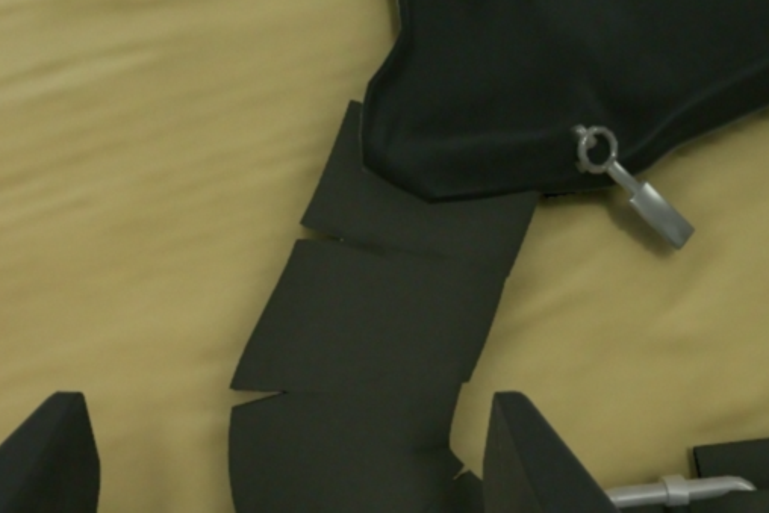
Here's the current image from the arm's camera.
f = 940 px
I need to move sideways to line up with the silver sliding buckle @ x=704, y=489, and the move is 0.065 m to the right.
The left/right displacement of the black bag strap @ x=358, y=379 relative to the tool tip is 0.009 m to the right.
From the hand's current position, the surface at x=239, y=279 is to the left.
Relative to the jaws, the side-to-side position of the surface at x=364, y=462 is 0.010 m to the right.
